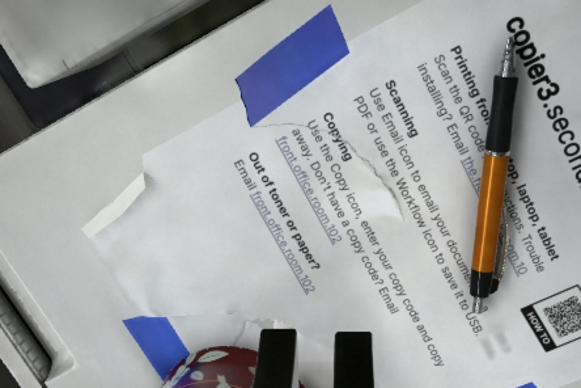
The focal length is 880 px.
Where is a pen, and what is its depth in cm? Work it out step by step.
Position in the image: (503, 133)
Edge pixels: (485, 297), (513, 36)
Apparent span = sqrt((513 - 485)**2 + (297 - 36)**2) = 262 px
Physical span ~ 12.9 cm
Depth = focal length * physical span / apparent span = 880 * 12.9 / 262 = 43.3 cm
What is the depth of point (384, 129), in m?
0.43
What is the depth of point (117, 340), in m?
0.50
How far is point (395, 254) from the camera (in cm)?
45.8
